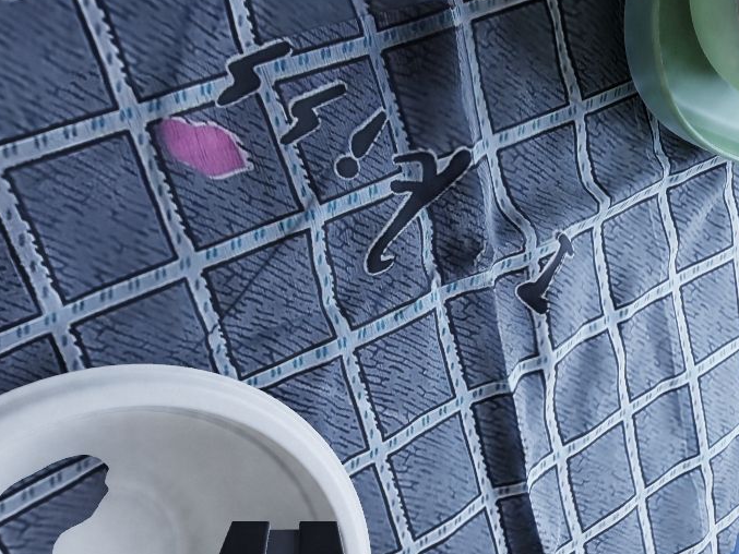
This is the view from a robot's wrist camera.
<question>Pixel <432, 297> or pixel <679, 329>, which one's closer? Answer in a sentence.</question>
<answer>Pixel <432, 297> is closer to the camera.</answer>
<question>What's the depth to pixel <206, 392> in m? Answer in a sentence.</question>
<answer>Its depth is about 0.163 m.</answer>
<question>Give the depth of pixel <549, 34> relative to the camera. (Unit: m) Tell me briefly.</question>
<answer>Estimated at 0.265 m.</answer>
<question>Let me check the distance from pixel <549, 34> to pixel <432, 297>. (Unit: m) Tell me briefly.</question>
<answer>Straight line: 0.102 m.</answer>
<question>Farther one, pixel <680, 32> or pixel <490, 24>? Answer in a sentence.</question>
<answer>Pixel <680, 32> is the farther one.</answer>
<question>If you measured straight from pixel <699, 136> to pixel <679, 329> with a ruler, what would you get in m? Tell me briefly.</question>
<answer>approx 0.092 m</answer>
